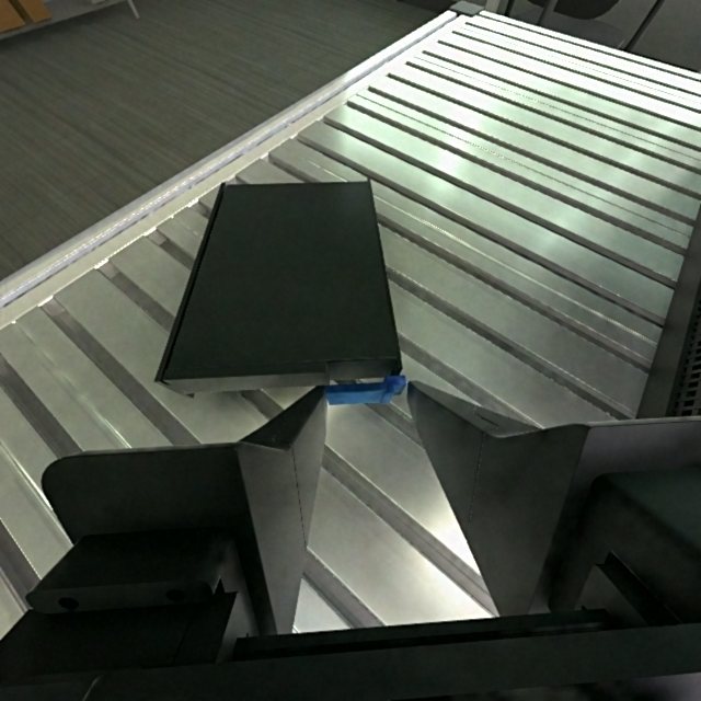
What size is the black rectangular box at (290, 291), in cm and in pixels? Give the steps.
Actual size ≈ 10.6 cm
Edge pixels: (183, 294), (389, 289)
Size in pixels = √((389 - 183)² + (294 - 289)²) = 206 px
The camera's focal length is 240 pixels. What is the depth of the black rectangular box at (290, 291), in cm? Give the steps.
Distance = focal length × actual size / size in pixels = 240 × 10.6 / 206 = 12.3 cm
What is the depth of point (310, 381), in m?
0.11
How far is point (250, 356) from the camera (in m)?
0.11
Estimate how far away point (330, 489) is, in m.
0.12
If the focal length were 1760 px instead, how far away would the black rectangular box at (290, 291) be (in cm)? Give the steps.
Distance = focal length × actual size / size in pixels = 1760 × 10.6 / 206 = 90.6 cm
